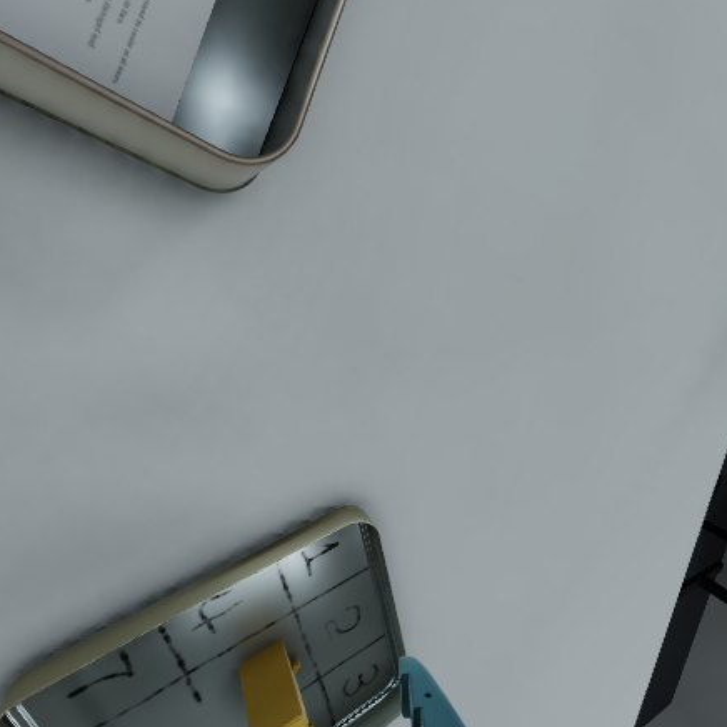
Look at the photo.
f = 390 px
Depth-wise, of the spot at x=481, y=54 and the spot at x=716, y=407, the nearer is the spot at x=481, y=54.
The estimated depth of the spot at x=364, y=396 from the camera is 20.5 centimetres.
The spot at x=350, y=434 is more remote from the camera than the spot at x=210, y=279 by 5.4 centimetres.
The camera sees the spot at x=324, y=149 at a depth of 15.7 centimetres.
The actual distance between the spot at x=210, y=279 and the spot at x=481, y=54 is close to 16.6 centimetres.
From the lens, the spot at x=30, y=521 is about 15.4 centimetres away.
